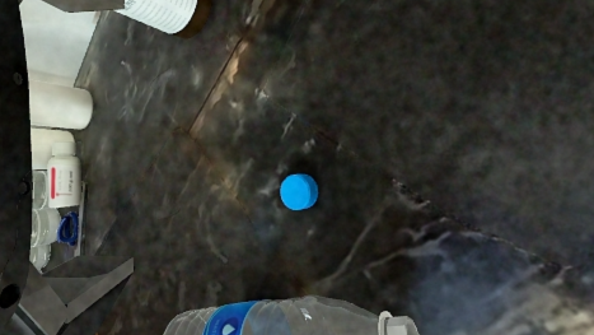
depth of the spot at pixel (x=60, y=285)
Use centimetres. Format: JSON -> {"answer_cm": 10.6}
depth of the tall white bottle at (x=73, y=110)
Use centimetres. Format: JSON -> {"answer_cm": 43.7}
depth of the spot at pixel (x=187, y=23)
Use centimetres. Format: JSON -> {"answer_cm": 31.4}
